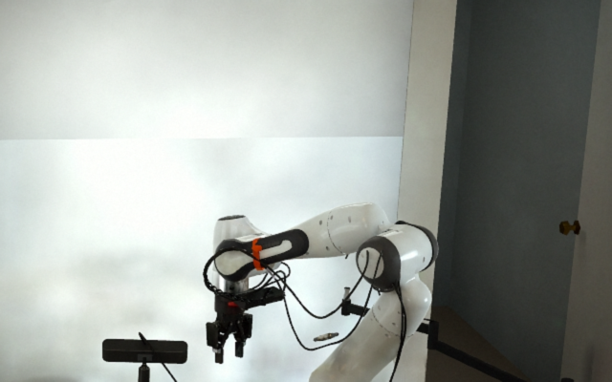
> Between pixel column 360, row 344 and pixel column 335, row 216, what's the distance (metres)?
about 0.29 m
> 2 m — is pixel column 263, row 109 closer than that to the camera? (Y/N)
N
> How far away does pixel column 416, row 196 sit from the point where this was shot (metres)?
about 4.51 m
> Tell me: pixel column 111, row 310 or pixel column 335, row 216, which is nearer the camera?
pixel column 335, row 216
